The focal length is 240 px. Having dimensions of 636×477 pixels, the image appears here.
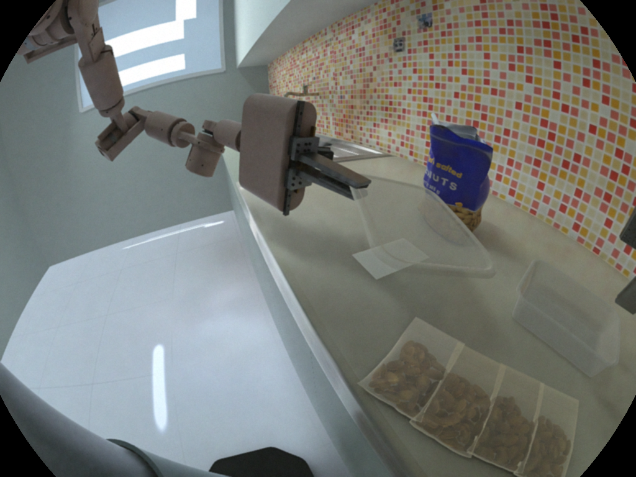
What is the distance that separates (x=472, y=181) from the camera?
11.49 inches

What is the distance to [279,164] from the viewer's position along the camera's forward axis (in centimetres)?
28.0

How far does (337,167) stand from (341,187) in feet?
0.086

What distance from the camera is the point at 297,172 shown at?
0.281m

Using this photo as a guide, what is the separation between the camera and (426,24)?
19.63 inches

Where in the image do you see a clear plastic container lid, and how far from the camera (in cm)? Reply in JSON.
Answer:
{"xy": [402, 253], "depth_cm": 16.2}

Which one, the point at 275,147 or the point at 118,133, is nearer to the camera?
the point at 275,147

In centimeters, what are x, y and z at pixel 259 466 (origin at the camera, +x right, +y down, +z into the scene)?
(-22.4, 87.0, 62.3)

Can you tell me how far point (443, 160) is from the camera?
30.9cm

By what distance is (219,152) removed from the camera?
1.355ft

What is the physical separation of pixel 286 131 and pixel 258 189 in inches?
3.90

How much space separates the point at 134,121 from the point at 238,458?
1167mm

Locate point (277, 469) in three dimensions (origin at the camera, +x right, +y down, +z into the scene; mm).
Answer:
(-153, 869, 619)

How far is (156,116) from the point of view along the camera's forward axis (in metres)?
0.404

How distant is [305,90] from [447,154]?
1210 mm

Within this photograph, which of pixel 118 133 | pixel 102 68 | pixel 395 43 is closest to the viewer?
pixel 102 68

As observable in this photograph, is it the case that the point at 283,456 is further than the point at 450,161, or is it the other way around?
the point at 283,456

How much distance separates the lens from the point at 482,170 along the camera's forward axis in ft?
0.896
